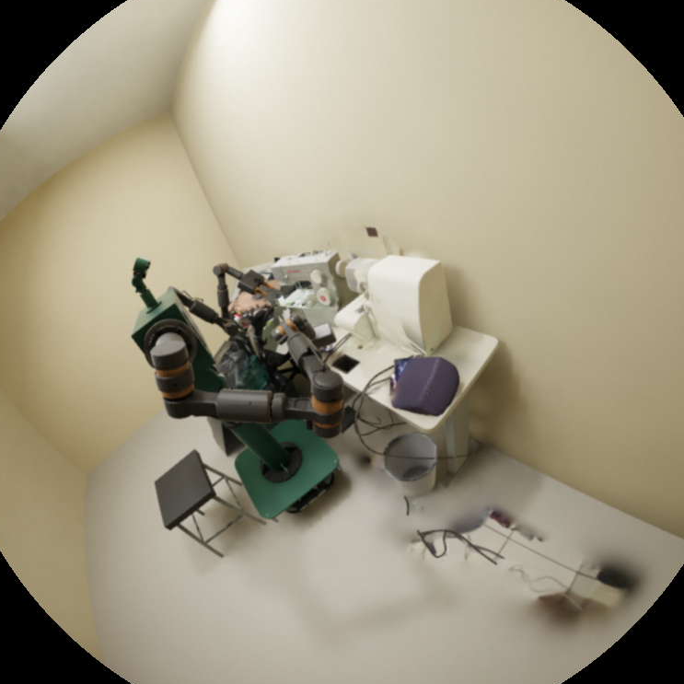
Q1. camera to point <237, 191> distance pls
(in inches)
A1. 66

Q2. Please report the distance between the lens and the white overlock machine at <413, 300>. (in inches)
A2. 30

Q3. Point <388, 591> nearer to the lens than the pinkish-brown garment at <244, 301>?
A3. Yes

Q4. Could you estimate how far the purple bag at <416, 381> is from the camera in inches?
A4. 30

Q5. What distance is point <158, 486> from the camera at in inches?
A5. 45

Q6. how far away is the pinkish-brown garment at <244, 301> from the purple bag at <416, 381>
(in inches)
A6. 50

